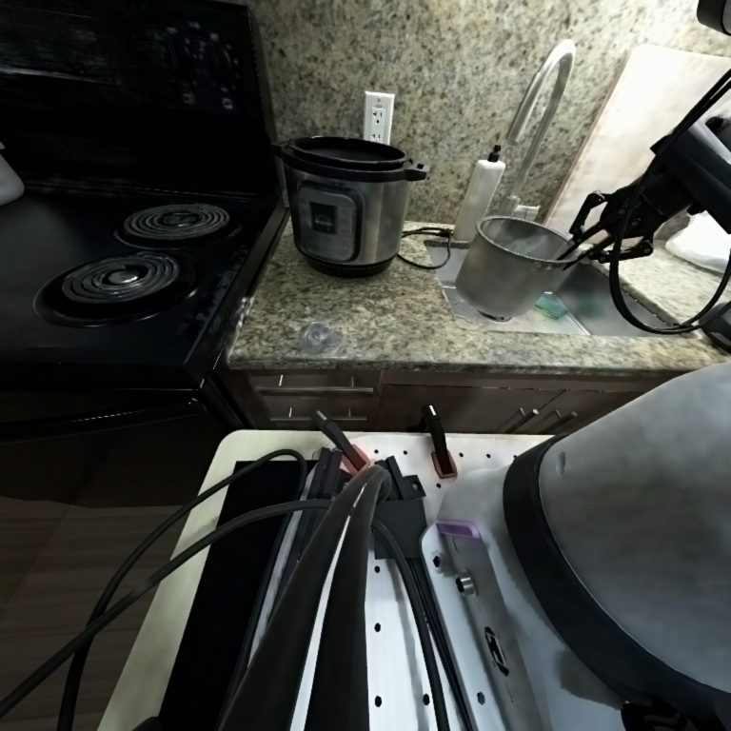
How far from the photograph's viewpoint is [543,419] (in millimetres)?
613

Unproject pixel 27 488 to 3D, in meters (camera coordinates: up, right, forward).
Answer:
(-0.316, -0.868, 0.598)

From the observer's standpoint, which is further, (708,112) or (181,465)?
(708,112)

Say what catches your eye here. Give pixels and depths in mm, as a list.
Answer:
- white soap bottle (472, 209): 629 mm

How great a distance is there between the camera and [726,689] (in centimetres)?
8.7

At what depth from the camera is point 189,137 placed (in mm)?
533

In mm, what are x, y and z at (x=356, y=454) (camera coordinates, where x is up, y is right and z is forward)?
(-116, -12, 302)

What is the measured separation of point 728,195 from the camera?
9.65 inches

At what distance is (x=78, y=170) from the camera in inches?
22.71

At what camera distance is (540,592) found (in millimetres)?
132

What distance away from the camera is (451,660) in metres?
0.190

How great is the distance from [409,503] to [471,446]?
13.5cm

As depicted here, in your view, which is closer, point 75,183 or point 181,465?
point 181,465

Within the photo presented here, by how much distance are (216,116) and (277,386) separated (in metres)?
0.591

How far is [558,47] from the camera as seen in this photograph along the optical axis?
414mm

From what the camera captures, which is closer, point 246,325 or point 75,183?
point 246,325

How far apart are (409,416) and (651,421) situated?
500 millimetres

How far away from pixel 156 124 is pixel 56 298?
1.518 feet
